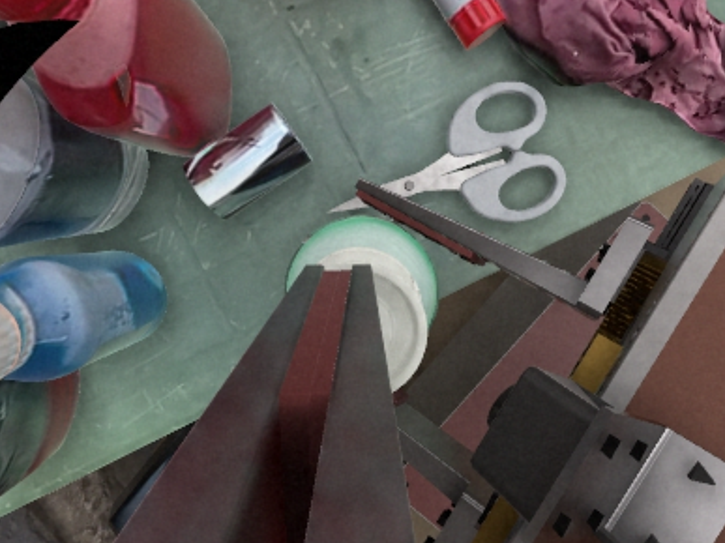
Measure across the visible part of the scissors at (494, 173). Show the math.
Actual size ≈ 6.9 cm
Endpoints: (447, 127), (537, 216)
Apparent size = √((537 - 447)² + (216 - 127)²) = 127 px
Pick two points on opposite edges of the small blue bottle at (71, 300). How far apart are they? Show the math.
Actual size ≈ 5.0 cm
Endpoints: (51, 254), (97, 361)
Apparent size = √((97 - 51)² + (361 - 254)²) = 116 px
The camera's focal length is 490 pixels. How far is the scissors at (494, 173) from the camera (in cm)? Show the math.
Distance from the camera = focal length × actual size / apparent size = 490 × 6.9 / 127 = 26.6 cm
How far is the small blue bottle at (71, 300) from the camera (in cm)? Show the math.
Distance from the camera = focal length × actual size / apparent size = 490 × 5.0 / 116 = 21.1 cm
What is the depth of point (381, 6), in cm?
26.7
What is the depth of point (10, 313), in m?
0.17
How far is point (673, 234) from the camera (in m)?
0.14
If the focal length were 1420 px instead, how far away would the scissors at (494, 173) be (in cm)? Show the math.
Distance from the camera = focal length × actual size / apparent size = 1420 × 6.9 / 127 = 77.1 cm
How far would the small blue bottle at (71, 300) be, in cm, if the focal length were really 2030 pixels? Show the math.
Distance from the camera = focal length × actual size / apparent size = 2030 × 5.0 / 116 = 87.5 cm
